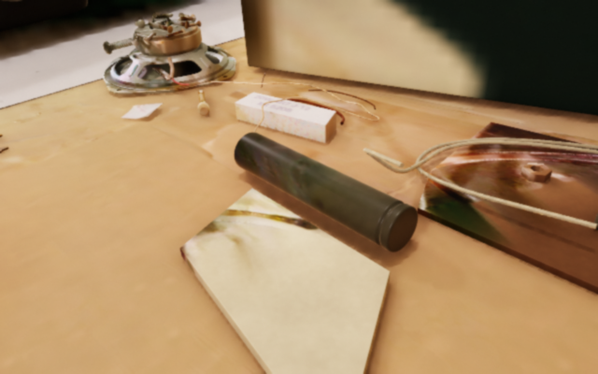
### Distance of the spot at 199,331 from the lens? A rough figure will do. Write numbers in words.
Nineteen centimetres.

### Distance from camera to the spot at 49,347: does it exceed 10 centimetres? Reply YES or NO.
YES.

### Looking at this photo, what's the depth of the spot at 18,365? A rough figure will do. Write numbers in words.
Eighteen centimetres.

### Checking: how far is the silver speaker @ 157,59 from my camera right now? A rough figure will do. Write numbers in words.
Forty-two centimetres.

